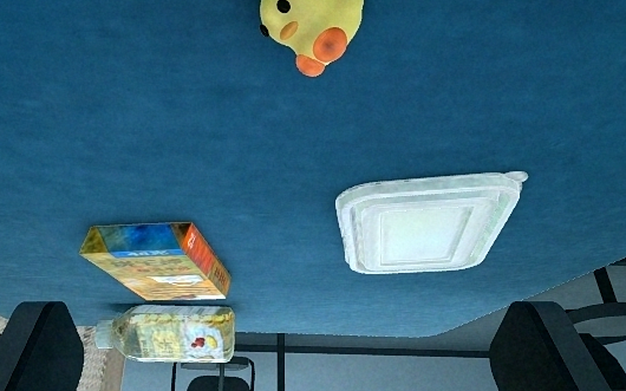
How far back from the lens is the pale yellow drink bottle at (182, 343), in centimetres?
around 57.4 cm
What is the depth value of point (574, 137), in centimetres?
around 27.4 cm
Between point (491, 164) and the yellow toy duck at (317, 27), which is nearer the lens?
the yellow toy duck at (317, 27)
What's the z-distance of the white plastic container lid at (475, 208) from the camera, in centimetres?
around 33.4 cm
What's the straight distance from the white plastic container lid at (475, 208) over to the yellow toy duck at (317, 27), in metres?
around 0.220 m
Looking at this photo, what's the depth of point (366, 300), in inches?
around 23.8 in
